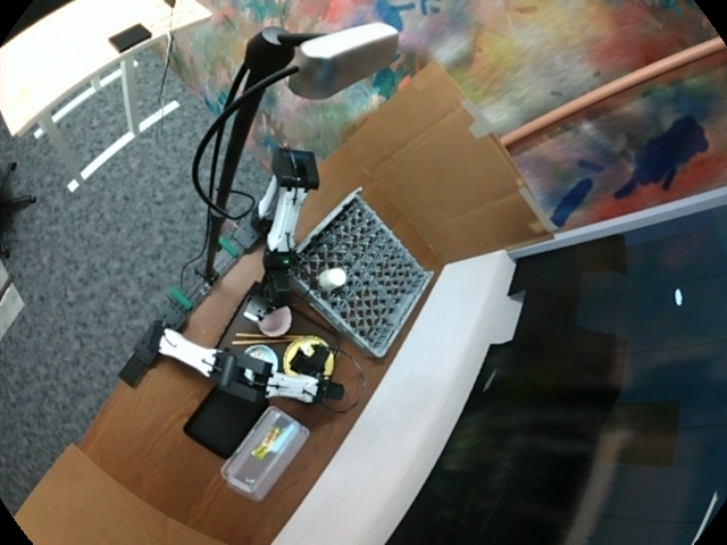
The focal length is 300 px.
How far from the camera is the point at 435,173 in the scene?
1.112 metres

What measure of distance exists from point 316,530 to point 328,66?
115.5 centimetres

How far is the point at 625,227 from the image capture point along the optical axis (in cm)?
74.9

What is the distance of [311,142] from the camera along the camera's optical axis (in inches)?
55.91

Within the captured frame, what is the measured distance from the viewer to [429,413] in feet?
2.791

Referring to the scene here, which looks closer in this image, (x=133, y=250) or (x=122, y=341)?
(x=122, y=341)

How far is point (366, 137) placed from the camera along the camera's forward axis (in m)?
1.159

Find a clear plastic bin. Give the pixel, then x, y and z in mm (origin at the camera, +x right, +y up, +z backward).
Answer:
(267, 474), at (-325, -683, -801)

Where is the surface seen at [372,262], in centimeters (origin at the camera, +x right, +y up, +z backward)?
(3.5, 4.0, -121.8)

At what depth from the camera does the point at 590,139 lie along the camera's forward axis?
2.225ft

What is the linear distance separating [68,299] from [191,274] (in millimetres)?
795

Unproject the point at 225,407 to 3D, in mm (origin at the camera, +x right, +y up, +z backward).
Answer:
(-450, -439, -821)

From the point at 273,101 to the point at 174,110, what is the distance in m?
0.849

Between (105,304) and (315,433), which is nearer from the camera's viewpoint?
(315,433)

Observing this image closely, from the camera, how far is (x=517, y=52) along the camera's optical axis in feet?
2.067

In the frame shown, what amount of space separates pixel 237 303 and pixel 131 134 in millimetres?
1488

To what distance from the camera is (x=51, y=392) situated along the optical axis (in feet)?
2.847

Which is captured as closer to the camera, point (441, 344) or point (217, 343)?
point (217, 343)

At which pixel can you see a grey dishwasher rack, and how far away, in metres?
[414,291], 1.275 metres

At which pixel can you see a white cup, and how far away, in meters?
(337, 278), 1.017 meters
